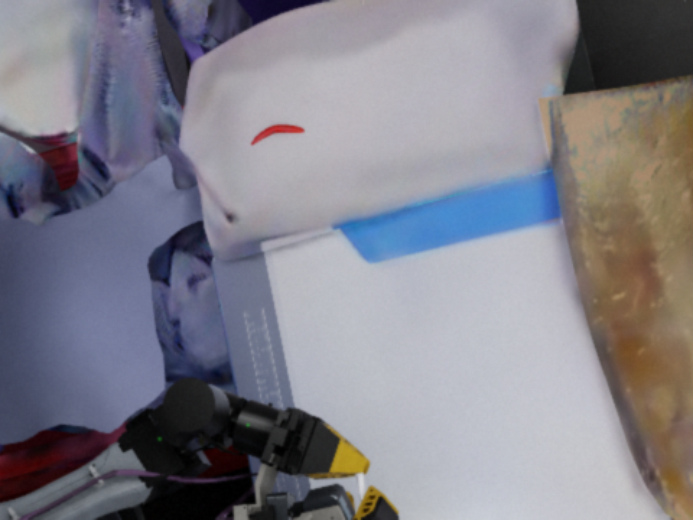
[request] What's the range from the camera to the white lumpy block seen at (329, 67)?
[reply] 2.90 metres
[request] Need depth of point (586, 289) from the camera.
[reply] 2.73 metres
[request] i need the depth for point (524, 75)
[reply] 2.82 metres
